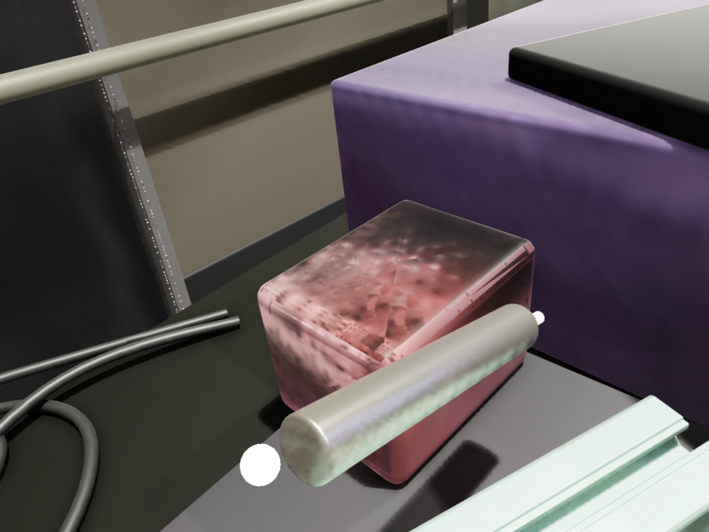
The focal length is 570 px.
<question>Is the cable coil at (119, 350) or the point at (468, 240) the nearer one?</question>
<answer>The point at (468, 240) is in front.</answer>
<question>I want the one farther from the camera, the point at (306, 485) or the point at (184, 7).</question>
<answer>It's the point at (184, 7).</answer>
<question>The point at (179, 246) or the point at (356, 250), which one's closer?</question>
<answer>That would be the point at (356, 250).</answer>
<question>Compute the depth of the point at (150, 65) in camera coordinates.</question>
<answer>About 1012 millimetres from the camera.</answer>
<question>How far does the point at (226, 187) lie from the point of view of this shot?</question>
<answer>I'd say 1204 millimetres.</answer>
